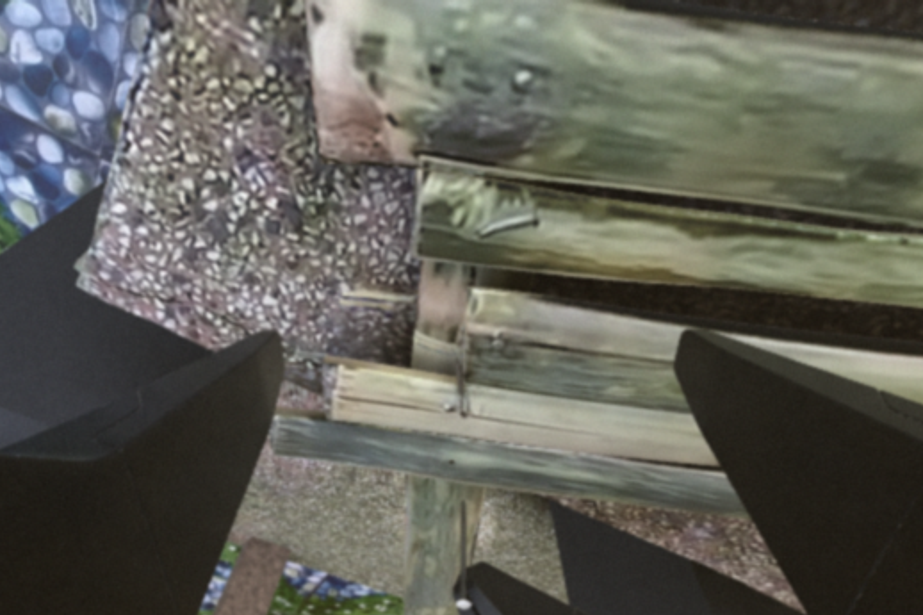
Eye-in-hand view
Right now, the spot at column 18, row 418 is 0.23 m from the gripper tips.
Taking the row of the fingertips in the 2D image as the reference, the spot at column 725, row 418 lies below it.
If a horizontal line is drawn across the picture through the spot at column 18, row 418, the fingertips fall above it.
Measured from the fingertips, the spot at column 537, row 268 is 0.04 m away.
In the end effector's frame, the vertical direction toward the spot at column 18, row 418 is down.
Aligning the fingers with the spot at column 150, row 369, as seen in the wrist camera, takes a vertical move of 0.09 m down.
